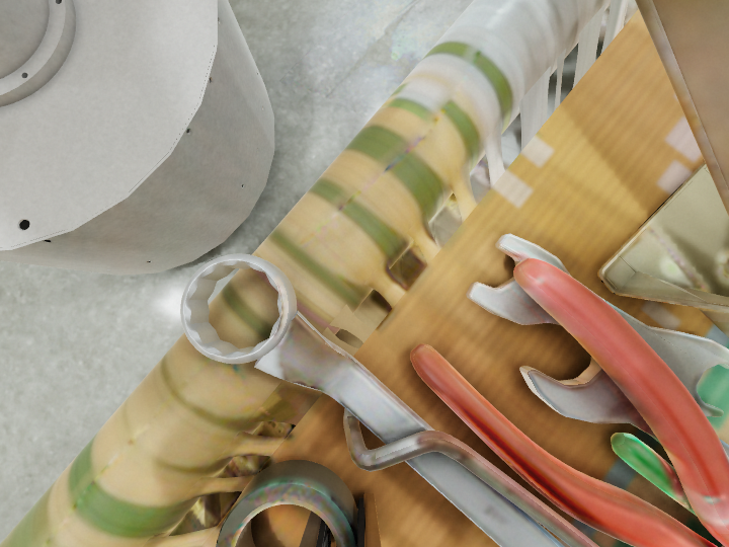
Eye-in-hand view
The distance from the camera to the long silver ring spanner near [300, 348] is 9.1 centimeters.
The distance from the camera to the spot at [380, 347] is 13.0 centimeters.
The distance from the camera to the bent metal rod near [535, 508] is 9.7 centimeters.
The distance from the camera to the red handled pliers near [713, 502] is 10.2 centimeters.
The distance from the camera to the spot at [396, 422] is 10.1 centimeters.
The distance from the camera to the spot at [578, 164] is 14.0 centimeters.
